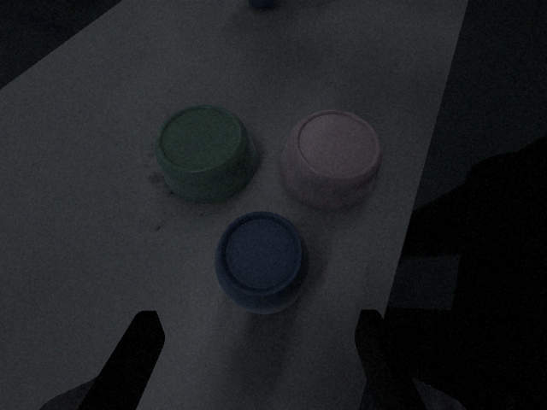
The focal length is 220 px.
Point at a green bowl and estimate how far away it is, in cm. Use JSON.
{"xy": [192, 168], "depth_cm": 21.3}
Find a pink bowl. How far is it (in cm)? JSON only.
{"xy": [322, 166], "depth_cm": 21.6}
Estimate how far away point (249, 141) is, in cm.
24.0
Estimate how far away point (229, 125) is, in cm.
23.6
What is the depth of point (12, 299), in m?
0.212
